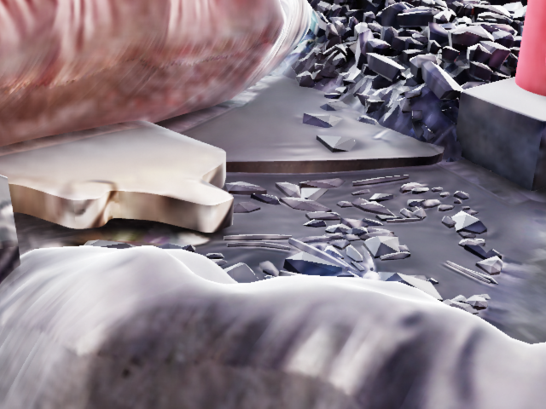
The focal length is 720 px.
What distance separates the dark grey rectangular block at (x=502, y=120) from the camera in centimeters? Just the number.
53.5
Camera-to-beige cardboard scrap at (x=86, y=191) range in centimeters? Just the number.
39.4
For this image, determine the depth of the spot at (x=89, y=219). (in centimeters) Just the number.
39.2
